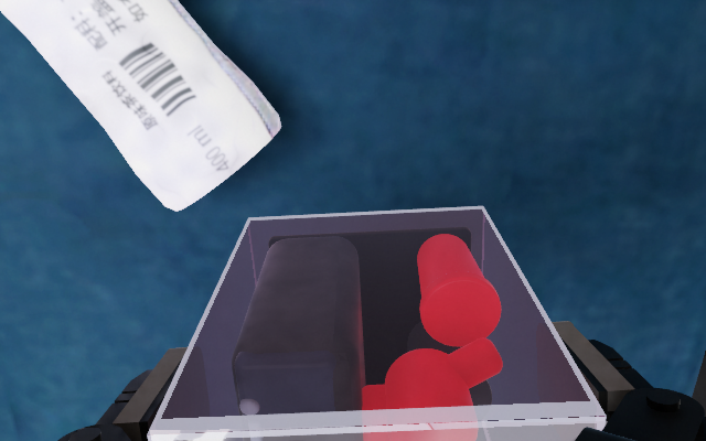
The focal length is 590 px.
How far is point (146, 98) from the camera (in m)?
0.22
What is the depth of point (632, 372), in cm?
12.0
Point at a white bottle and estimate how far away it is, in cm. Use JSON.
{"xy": [161, 82], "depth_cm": 22.1}
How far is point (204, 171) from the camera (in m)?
0.23
